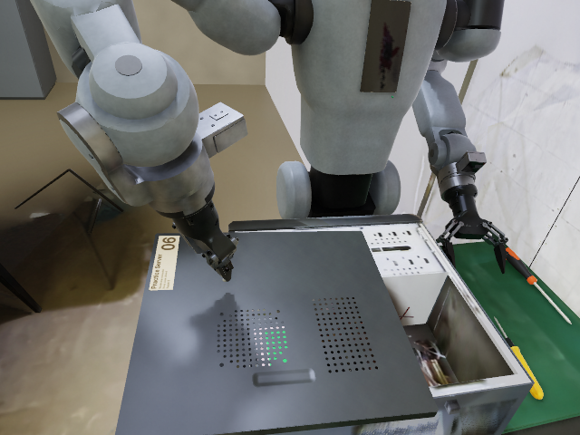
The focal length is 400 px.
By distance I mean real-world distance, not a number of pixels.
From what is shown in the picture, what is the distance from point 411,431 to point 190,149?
17.77 inches

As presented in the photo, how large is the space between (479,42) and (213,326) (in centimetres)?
68.4

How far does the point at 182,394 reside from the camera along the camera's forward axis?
46.2 cm

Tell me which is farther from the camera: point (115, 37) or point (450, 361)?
point (450, 361)

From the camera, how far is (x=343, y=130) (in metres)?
0.759

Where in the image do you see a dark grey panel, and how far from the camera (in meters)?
(170, 360), 0.495 meters

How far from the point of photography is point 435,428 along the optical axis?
530 mm

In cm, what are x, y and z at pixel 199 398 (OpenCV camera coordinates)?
(-10.3, 20.6, 46.0)

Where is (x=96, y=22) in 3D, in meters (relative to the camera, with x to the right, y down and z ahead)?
(-0.150, -0.151, 0.314)

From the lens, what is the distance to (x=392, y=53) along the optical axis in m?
0.679

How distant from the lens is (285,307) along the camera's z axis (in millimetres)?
576

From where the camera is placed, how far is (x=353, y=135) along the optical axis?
770 millimetres

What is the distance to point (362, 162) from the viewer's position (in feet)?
2.685

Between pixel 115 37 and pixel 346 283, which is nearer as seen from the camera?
pixel 115 37

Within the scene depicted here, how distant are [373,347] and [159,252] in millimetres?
357

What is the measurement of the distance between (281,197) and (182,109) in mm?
603

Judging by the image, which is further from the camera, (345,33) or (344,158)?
(344,158)

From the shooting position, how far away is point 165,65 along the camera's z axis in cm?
30.7
